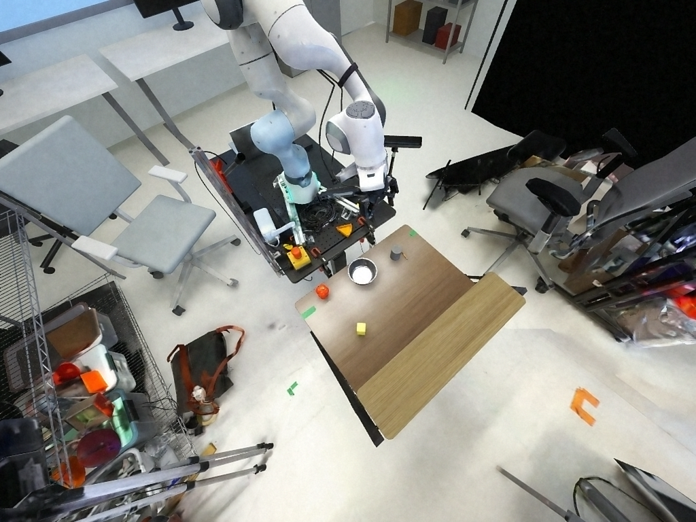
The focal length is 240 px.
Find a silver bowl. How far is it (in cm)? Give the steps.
Pixel: (356, 272)
Endpoints: (352, 280), (372, 261)
Apparent size = √((372 - 352)² + (280 - 261)²) = 28 px
True size ≈ 11.7 cm
Depth = focal length × true size / apparent size = 240 × 11.7 / 28 = 100.3 cm
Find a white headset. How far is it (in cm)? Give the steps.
Pixel: (270, 228)
Endpoints: (254, 211), (281, 233)
Apparent size = √((281 - 254)² + (233 - 211)²) = 35 px
True size ≈ 15.7 cm
Depth = focal length × true size / apparent size = 240 × 15.7 / 35 = 107.7 cm
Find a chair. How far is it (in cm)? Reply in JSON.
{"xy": [57, 179], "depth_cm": 115.9}
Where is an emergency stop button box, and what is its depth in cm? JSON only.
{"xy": [303, 261], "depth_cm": 99.2}
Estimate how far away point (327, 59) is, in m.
0.590
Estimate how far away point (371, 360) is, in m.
0.854
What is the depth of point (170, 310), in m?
1.709
